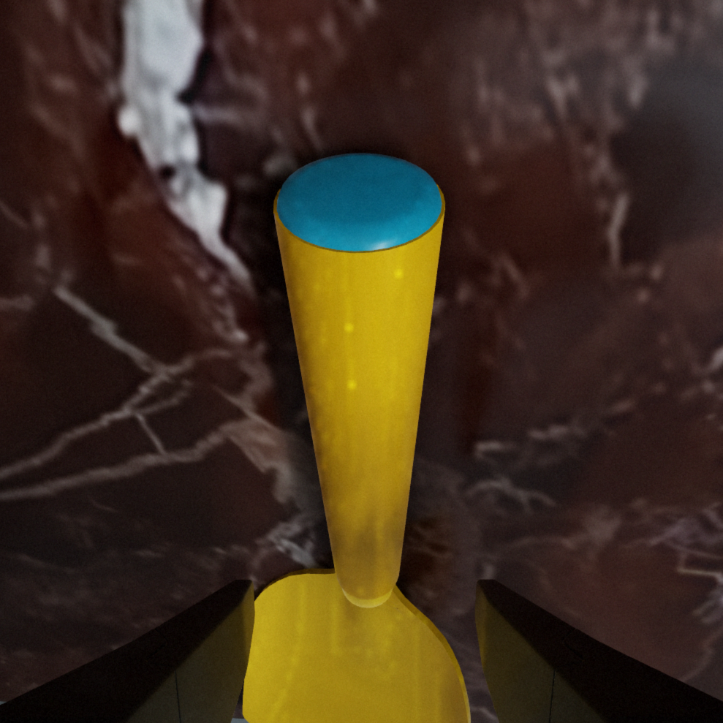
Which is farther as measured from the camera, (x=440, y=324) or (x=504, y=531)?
(x=504, y=531)

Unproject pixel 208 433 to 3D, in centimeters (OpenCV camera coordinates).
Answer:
(-3.4, 1.6, 17.9)

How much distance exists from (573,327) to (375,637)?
105 millimetres

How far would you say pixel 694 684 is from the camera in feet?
0.821

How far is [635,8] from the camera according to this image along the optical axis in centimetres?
11.8

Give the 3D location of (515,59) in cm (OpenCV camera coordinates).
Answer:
(2.3, -4.6, 12.3)

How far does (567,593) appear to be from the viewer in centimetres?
21.8

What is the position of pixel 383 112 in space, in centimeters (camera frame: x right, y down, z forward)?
(0.3, -4.0, 12.9)

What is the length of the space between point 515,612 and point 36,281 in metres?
0.110

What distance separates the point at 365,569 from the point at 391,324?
76 mm

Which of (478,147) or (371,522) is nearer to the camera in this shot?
(478,147)

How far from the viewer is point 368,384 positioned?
135mm

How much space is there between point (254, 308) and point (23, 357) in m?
0.050

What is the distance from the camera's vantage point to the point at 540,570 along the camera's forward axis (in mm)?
211

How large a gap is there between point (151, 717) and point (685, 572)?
0.488 ft

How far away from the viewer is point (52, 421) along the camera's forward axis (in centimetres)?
17.7

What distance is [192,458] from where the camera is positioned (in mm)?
184

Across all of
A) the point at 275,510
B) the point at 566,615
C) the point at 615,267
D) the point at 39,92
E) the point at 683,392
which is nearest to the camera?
the point at 39,92

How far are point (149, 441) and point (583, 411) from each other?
0.095 metres

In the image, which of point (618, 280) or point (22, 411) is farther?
point (22, 411)

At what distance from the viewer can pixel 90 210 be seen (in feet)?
0.464

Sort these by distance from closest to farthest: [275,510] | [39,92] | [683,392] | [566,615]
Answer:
1. [39,92]
2. [683,392]
3. [275,510]
4. [566,615]

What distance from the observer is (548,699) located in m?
0.129
